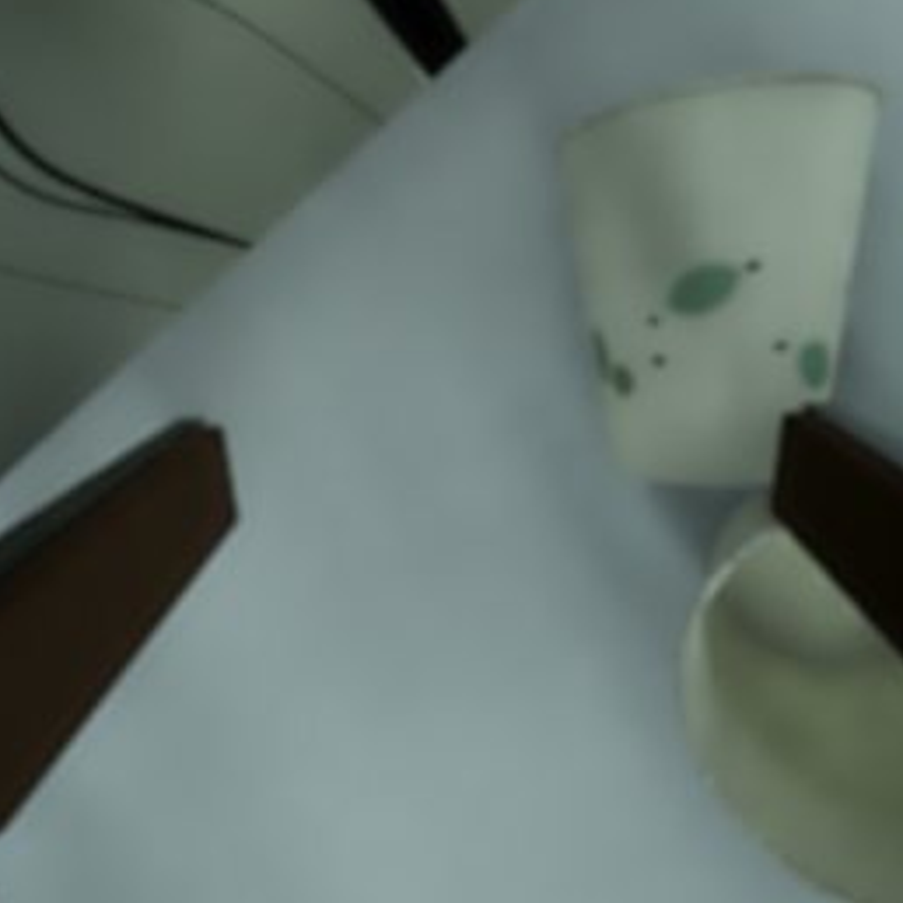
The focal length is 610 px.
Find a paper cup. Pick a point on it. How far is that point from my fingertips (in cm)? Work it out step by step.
Where the fingertips would meet: pixel (499, 469), depth ≈ 8.3 cm
Paper cup: pixel (684, 292), depth ≈ 13.0 cm
Ahead = object depth - fingertip depth = 13.0 - 8.3 = 4.7 cm
Right of the fingertips ≈ 4.3 cm
Down from the fingertips ≈ -3.3 cm
Total distance = sqrt(ahead^2 + right^2 + down^2) = sqrt(4.7^2 + 4.3^2 + (-3.3)^2) = 7.2 cm
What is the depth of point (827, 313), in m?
0.132
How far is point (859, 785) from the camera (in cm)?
13.0
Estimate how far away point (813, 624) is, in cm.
17.3
